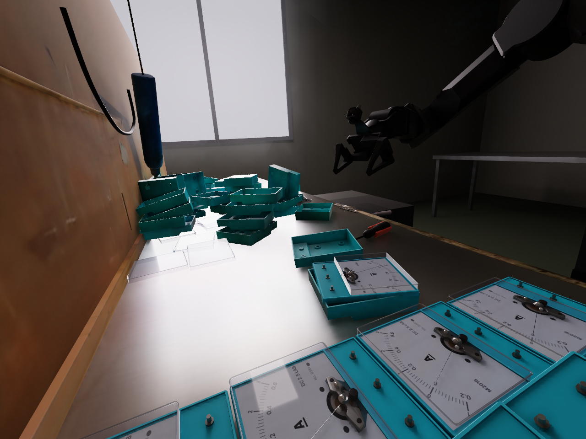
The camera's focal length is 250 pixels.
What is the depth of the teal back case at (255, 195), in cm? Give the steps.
Physical size ≈ 13.5 cm
Opposite edges: (229, 197), (282, 195)
Apparent size = √((282 - 229)² + (197 - 195)²) = 53 px
Distance = focal length × physical size / apparent size = 250 × 13.5 / 53 = 63.7 cm
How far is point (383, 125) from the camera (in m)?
0.63
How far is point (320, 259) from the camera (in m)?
0.41
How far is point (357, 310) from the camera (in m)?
0.29
